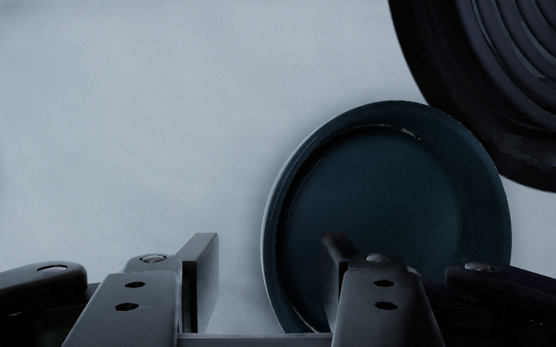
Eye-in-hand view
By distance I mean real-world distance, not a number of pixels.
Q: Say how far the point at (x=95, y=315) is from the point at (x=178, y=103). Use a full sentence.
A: The distance of the point at (x=95, y=315) from the point at (x=178, y=103) is about 150 mm.
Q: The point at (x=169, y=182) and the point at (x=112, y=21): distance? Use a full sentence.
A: The Euclidean distance from the point at (x=169, y=182) to the point at (x=112, y=21) measures 70 mm.
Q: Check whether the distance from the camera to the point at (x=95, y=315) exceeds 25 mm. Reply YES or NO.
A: YES
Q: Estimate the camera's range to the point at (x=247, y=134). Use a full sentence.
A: The distance between the camera and the point at (x=247, y=134) comes out to 204 mm.
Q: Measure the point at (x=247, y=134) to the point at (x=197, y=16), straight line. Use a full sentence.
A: The estimated distance from the point at (x=197, y=16) to the point at (x=247, y=134) is 55 mm.
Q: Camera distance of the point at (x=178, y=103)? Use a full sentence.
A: The point at (x=178, y=103) is at a depth of 194 mm.
